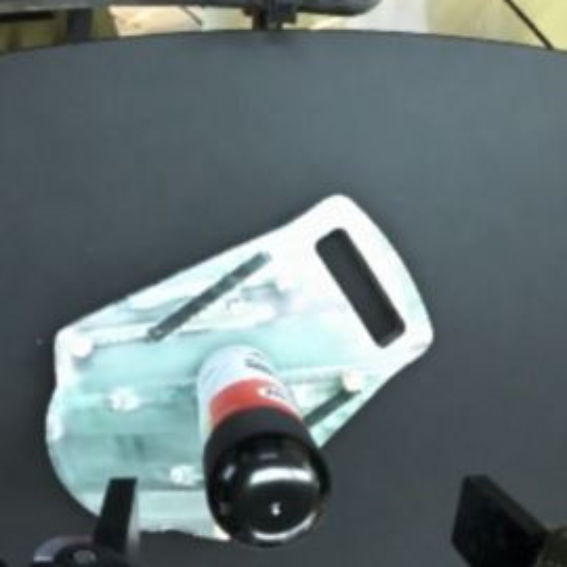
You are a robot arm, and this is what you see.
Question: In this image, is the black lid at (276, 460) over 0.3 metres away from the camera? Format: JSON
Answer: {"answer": false}

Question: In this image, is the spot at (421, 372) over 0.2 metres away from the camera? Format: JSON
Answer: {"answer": true}

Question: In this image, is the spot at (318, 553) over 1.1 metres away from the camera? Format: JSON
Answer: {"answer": false}

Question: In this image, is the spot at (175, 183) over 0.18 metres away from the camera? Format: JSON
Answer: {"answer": true}

